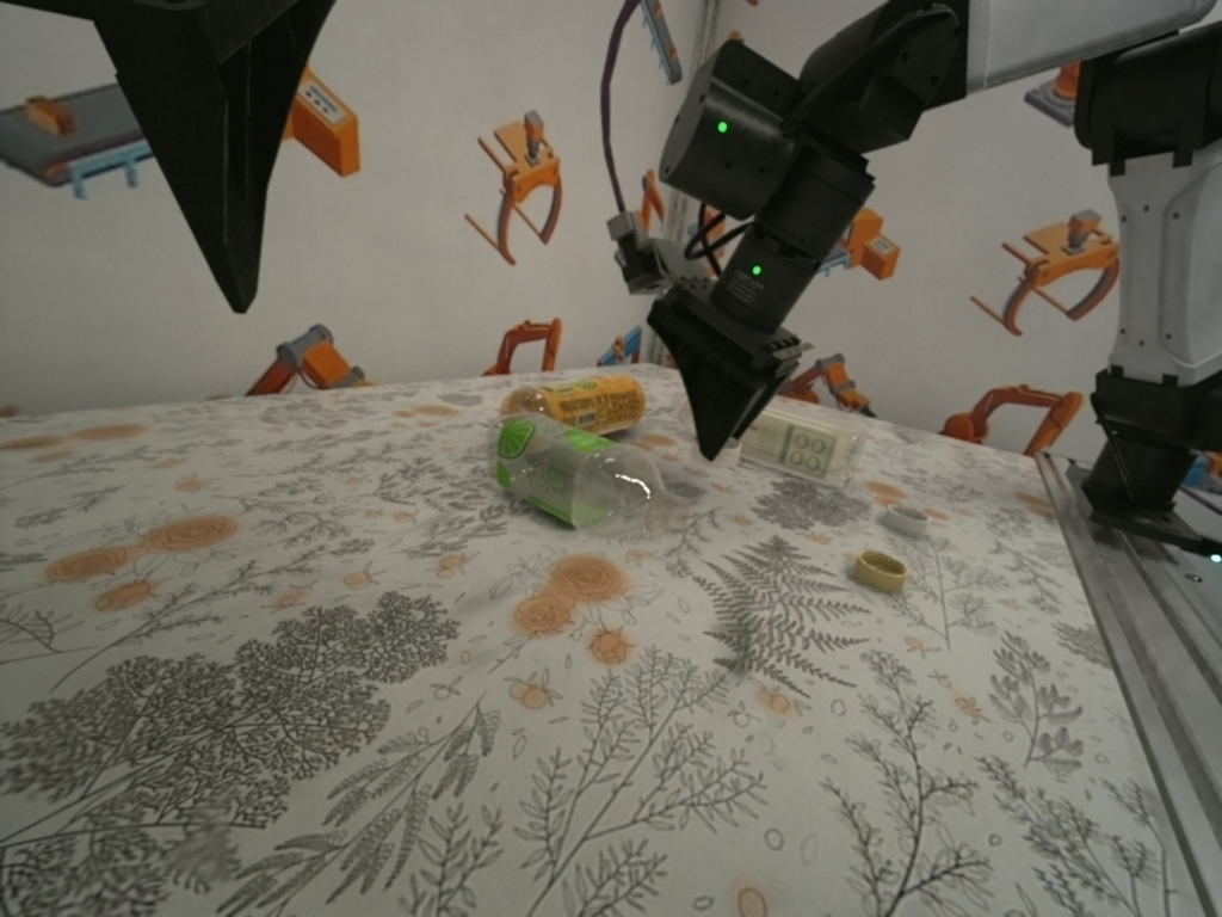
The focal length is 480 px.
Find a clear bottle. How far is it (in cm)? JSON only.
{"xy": [557, 461], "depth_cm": 31.9}
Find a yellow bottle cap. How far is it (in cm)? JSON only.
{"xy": [884, 576], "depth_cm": 30.5}
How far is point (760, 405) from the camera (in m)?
0.389
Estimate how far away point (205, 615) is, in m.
0.216
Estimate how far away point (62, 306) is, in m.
0.410
